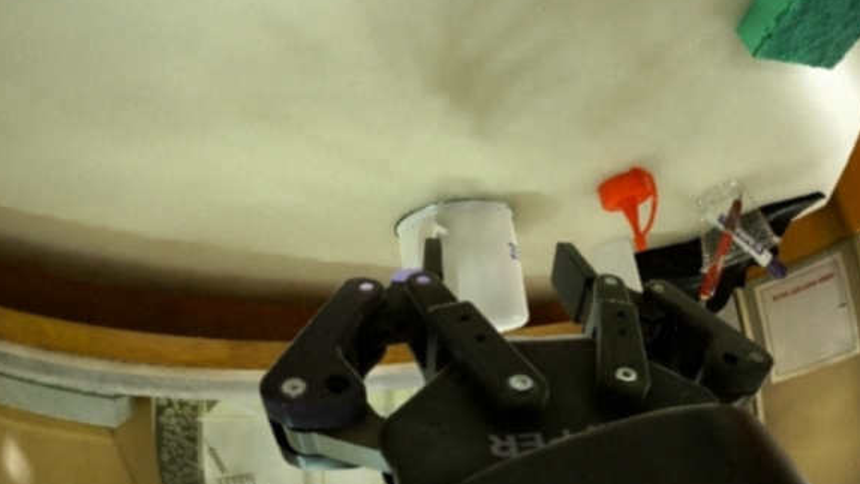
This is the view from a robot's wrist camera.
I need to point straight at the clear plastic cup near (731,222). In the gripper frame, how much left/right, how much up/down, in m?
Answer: 0.247 to the right; 0.025 down
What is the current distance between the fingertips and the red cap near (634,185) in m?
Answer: 0.138
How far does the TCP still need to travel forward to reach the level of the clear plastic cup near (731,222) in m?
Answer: 0.094
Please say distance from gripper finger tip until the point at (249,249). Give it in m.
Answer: 0.232
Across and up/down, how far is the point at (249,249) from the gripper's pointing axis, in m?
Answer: 0.192 to the left; 0.051 down
